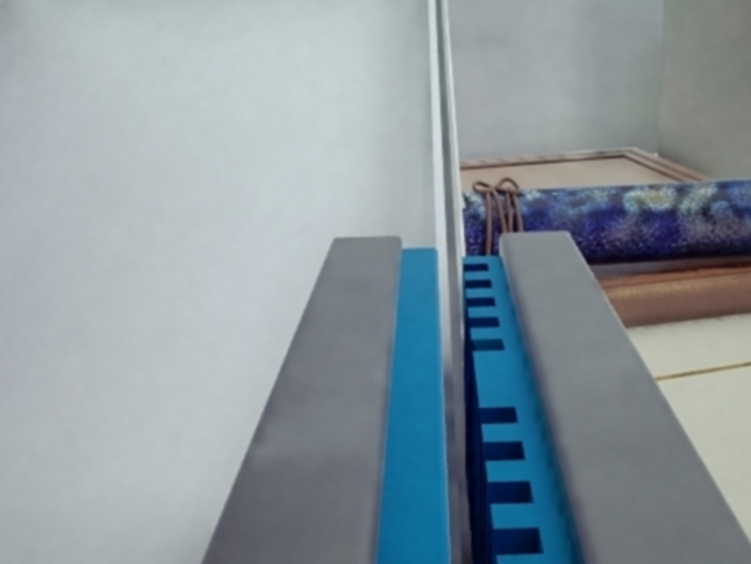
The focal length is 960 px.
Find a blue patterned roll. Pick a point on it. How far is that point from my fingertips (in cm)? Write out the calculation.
Where the fingertips would meet: pixel (453, 360), depth ≈ 8.5 cm
Blue patterned roll: pixel (741, 224), depth ≈ 44.0 cm
Forward = object depth - fingertip depth = 44.0 - 8.5 = 35.5 cm
Right of the fingertips ≈ 13.8 cm
Down from the fingertips ≈ -5.2 cm
Straight-line distance = √(forward² + right² + down²) = √(35.5² + 13.8² + (-5.2)²) = 38.4 cm
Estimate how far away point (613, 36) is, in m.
0.772
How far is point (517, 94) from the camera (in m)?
0.765
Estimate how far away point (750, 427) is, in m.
0.347
